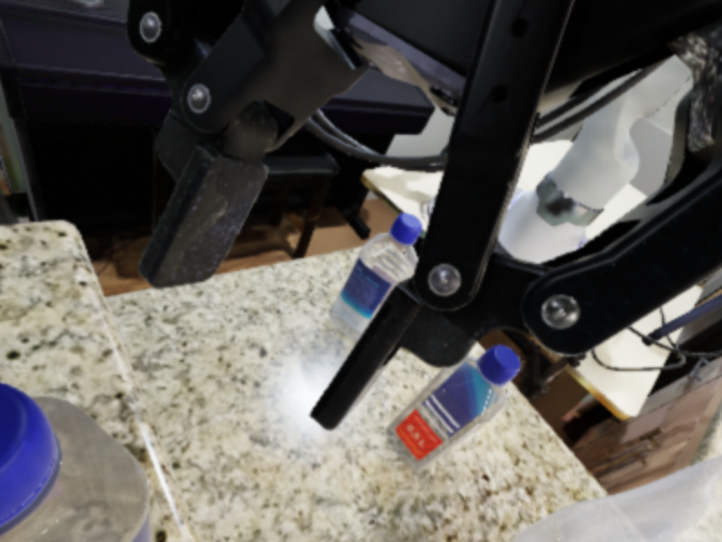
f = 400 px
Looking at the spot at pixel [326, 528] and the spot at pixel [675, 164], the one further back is the spot at pixel [326, 528].
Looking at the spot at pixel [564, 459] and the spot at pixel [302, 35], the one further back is the spot at pixel [564, 459].
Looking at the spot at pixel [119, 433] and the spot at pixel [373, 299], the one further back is the spot at pixel [373, 299].
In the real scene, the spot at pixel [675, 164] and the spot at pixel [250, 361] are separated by 43.2 centimeters, point to point.
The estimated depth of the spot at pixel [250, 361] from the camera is 44.7 centimeters.
